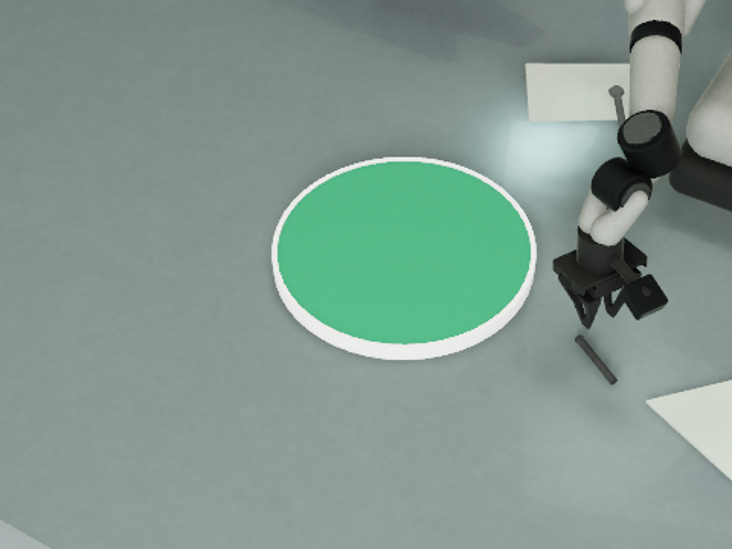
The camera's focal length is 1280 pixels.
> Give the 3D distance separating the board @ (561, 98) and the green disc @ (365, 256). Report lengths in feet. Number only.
1.6
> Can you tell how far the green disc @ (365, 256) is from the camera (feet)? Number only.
5.9
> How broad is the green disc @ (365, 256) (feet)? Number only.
1.2
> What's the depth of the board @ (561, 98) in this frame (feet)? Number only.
6.8
